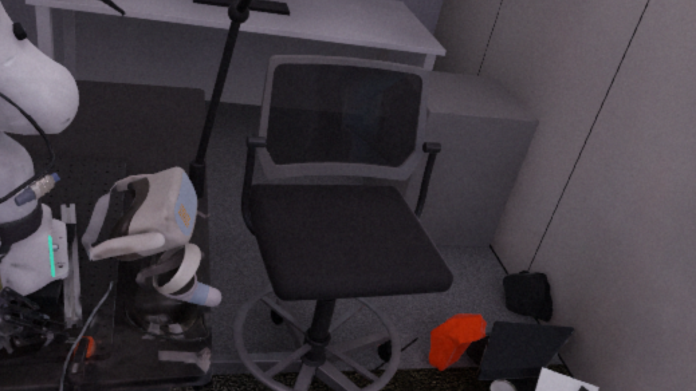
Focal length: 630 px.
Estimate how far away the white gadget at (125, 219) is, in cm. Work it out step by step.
True span ~ 18.6 cm
Edge pixels: (86, 231), (196, 199)
Span in pixels = sqrt((196 - 86)**2 + (231 - 199)**2) = 115 px
Depth = focal length * true span / span in pixels = 630 * 18.6 / 115 = 101.9 cm
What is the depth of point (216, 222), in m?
2.744
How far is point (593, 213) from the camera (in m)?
2.311
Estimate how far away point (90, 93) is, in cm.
173.1
